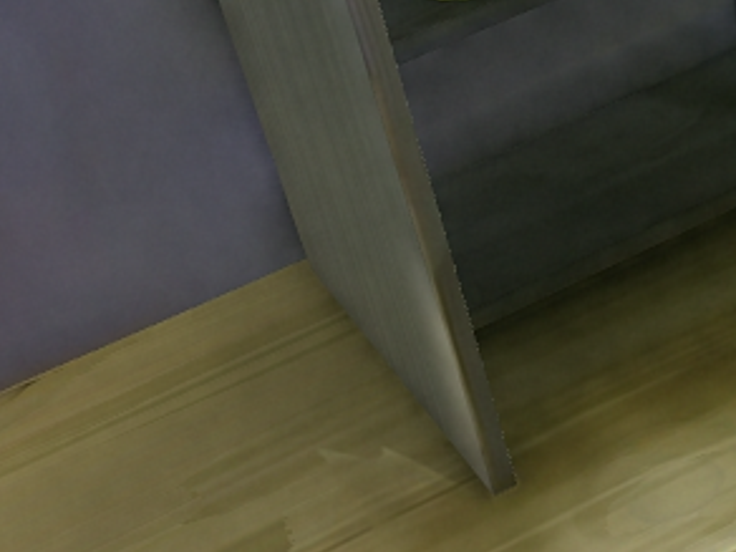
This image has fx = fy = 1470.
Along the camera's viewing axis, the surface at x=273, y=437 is 746 mm out.
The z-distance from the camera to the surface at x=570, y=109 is 910 mm.
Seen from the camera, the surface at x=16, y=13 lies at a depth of 761 mm.
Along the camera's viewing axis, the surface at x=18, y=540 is 733 mm out.
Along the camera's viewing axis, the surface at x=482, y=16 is 689 mm out.
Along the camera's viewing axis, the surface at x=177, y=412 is 789 mm out.
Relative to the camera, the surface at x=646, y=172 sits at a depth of 825 mm.
